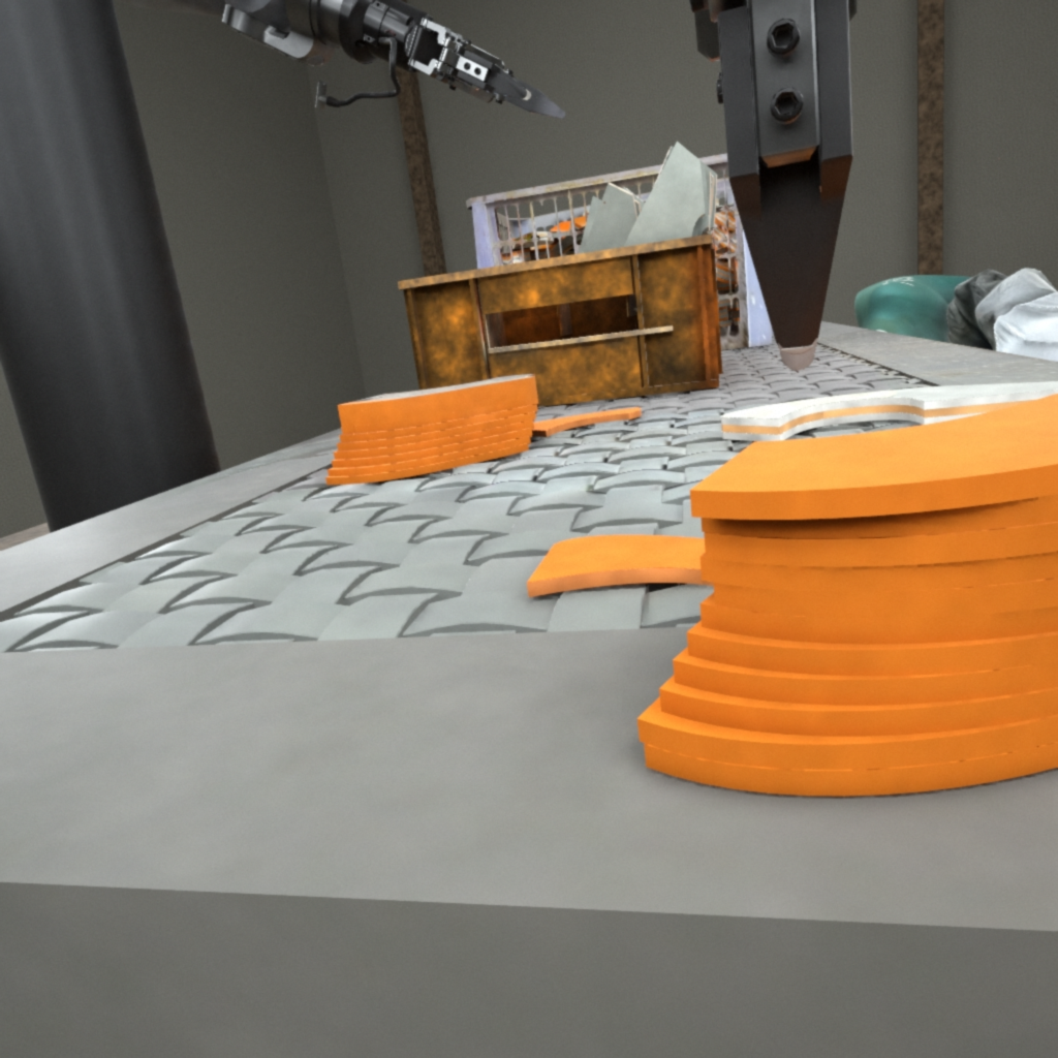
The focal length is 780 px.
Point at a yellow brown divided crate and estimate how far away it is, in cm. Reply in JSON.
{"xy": [655, 348], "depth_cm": 69.2}
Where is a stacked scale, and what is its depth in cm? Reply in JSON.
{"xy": [506, 383], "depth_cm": 48.8}
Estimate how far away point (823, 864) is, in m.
0.109
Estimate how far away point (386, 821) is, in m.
0.131
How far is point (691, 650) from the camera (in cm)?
13.5
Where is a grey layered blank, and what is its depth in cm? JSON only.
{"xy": [681, 193], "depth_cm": 66.8}
